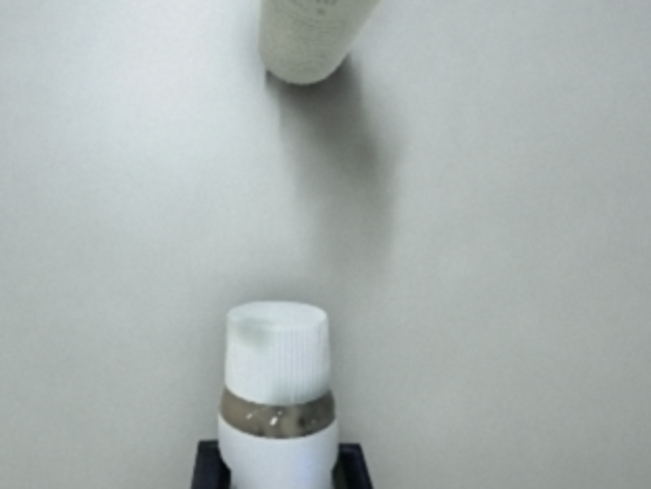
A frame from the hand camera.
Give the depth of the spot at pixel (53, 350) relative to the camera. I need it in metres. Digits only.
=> 0.107
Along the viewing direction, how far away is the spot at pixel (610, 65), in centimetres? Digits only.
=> 12.6
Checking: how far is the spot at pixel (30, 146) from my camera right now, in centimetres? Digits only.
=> 10.0
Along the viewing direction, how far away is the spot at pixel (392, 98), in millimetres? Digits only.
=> 116
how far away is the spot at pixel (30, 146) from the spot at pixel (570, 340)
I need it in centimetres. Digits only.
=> 14.9
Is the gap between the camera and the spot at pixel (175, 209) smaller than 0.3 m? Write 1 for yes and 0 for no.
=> 1
